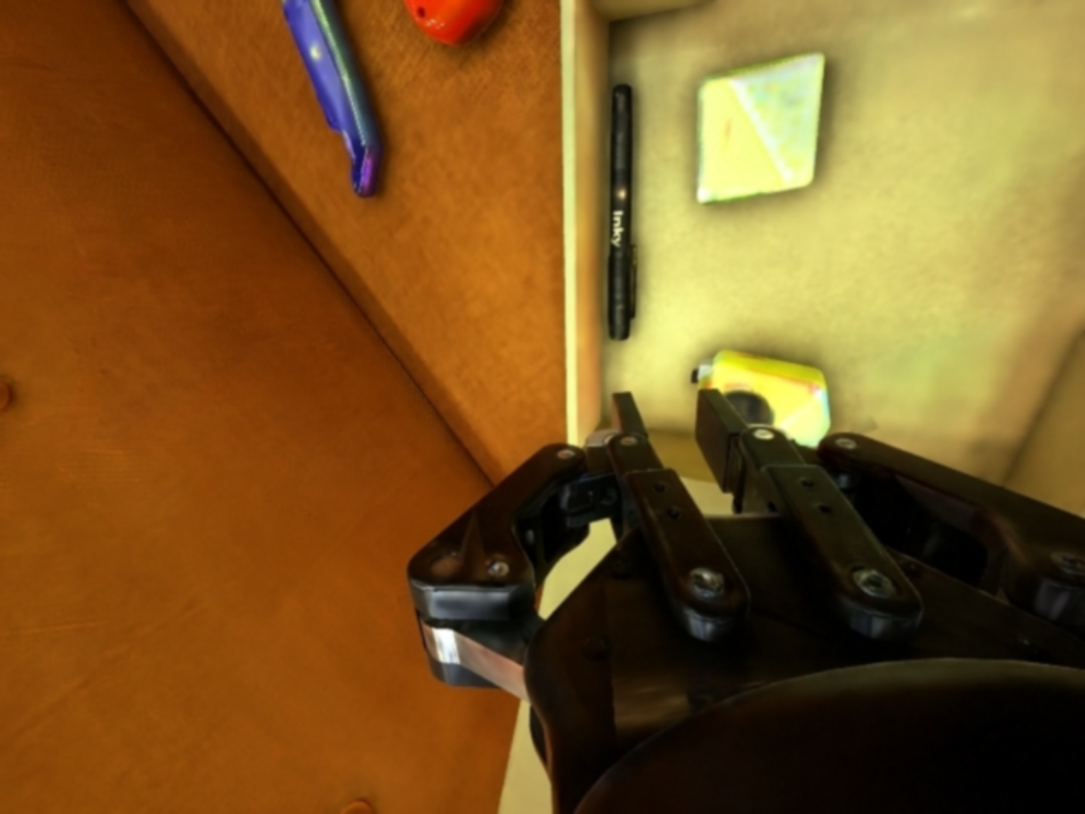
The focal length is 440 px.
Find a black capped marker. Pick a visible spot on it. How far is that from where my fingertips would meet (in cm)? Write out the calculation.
Where the fingertips would meet: pixel (662, 416), depth ≈ 16.8 cm
Black capped marker: pixel (625, 280), depth ≈ 26.6 cm
Ahead = object depth - fingertip depth = 26.6 - 16.8 = 9.8 cm
Right of the fingertips ≈ 0.5 cm
Down from the fingertips ≈ -8.0 cm
Total distance = sqrt(ahead^2 + right^2 + down^2) = sqrt(9.8^2 + 0.5^2 + (-8.0)^2) = 12.7 cm
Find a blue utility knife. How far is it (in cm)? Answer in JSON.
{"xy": [334, 45], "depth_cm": 28.0}
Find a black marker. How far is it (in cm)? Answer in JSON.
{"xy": [623, 166], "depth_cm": 24.2}
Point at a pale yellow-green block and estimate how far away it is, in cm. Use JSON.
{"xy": [733, 129], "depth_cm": 20.7}
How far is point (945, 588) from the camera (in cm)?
7.4
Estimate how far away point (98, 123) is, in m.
0.315
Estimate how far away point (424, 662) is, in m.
0.326
